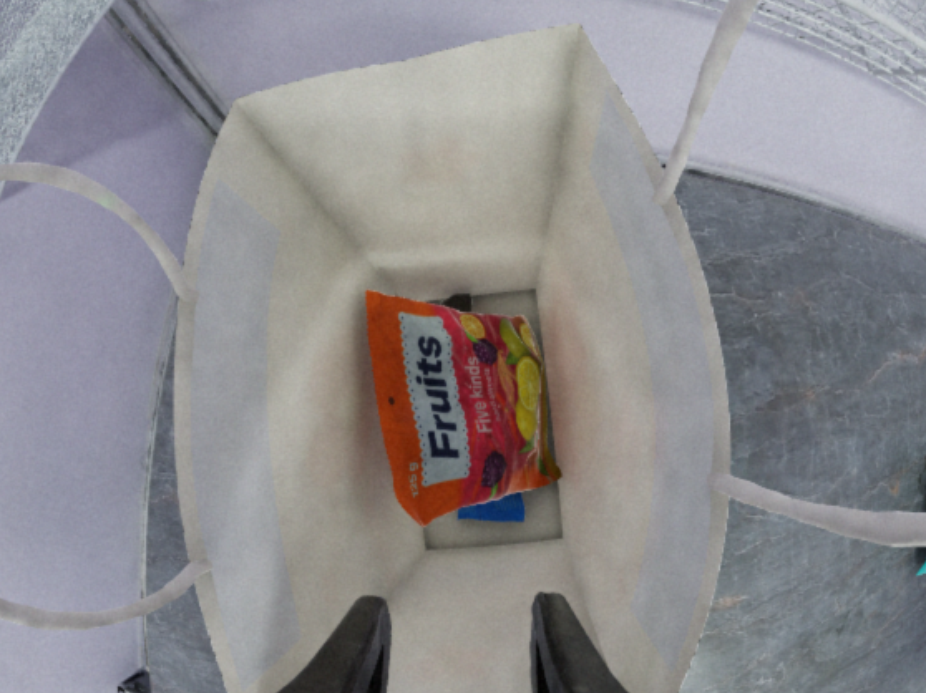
In camera coordinates, the mesh basket at 92,27 has a depth of 13.4 cm.
The remaining forward travel before the fingers are even with pixel 594,605 is 5.8 cm.
In the photo, the mesh basket at 92,27 is found to the left of the gripper.
Lining my fingers up with the orange snack bag at 467,426 takes a sideways move of 0.2 cm to the right.
